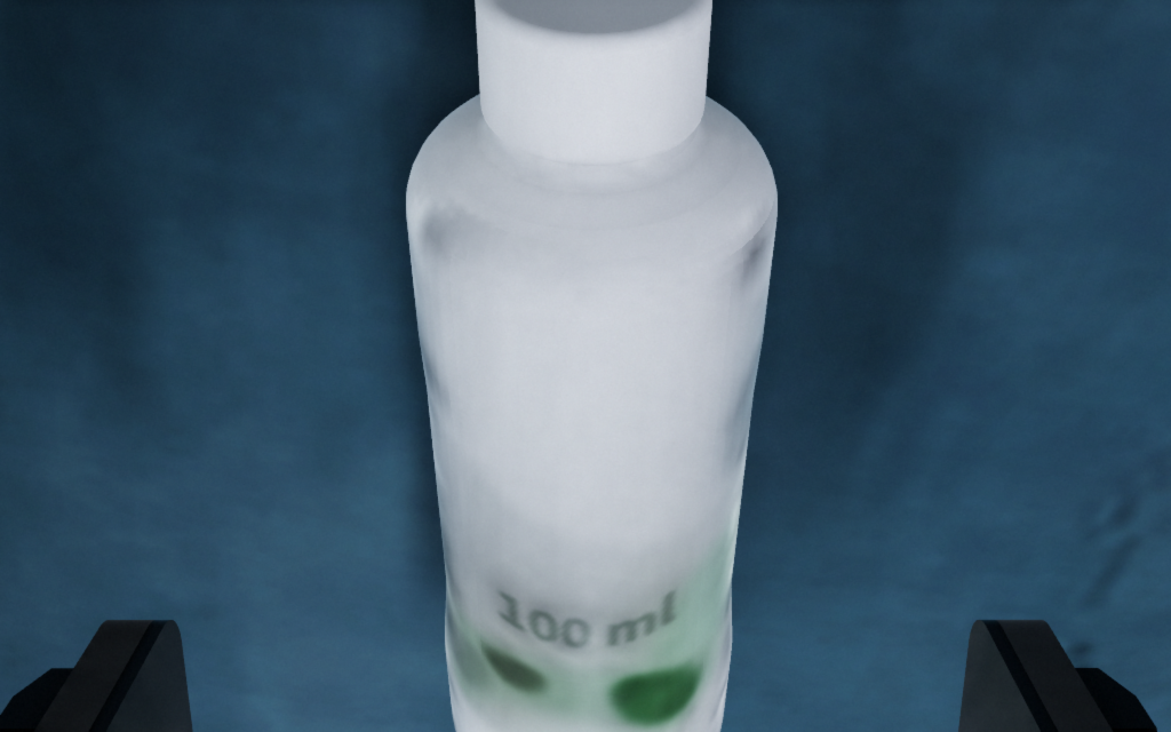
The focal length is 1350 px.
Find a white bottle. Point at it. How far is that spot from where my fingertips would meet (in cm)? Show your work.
Where the fingertips would meet: pixel (575, 661), depth ≈ 15.3 cm
White bottle: pixel (576, 342), depth ≈ 12.3 cm
Ahead = object depth - fingertip depth = 12.3 - 15.3 = -3.0 cm
Right of the fingertips ≈ 0.0 cm
Down from the fingertips ≈ -3.6 cm
Distance = √(ahead² + right² + down²) = √((-3.0)² + 0.0² + (-3.6)²) = 4.7 cm
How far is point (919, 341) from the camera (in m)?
0.172
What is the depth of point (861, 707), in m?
0.226
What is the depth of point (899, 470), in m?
0.188
